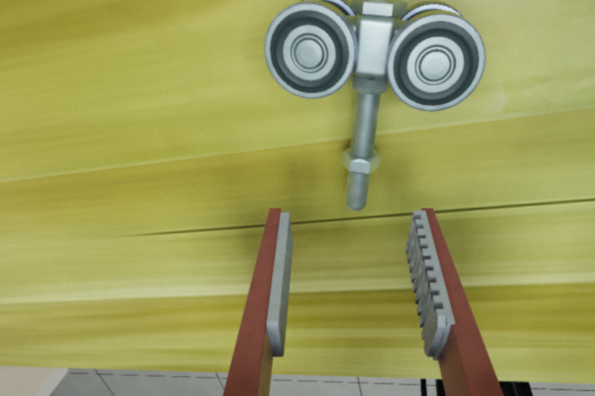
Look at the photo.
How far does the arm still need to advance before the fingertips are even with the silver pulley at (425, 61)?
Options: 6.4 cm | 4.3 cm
4.3 cm
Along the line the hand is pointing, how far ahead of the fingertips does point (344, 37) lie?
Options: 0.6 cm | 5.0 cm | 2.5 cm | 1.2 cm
5.0 cm
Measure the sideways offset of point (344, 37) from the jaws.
left by 0.2 cm
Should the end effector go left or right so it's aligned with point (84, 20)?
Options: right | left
left
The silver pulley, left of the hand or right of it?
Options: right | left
right
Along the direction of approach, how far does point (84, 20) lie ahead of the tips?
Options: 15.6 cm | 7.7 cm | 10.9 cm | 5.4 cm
10.9 cm
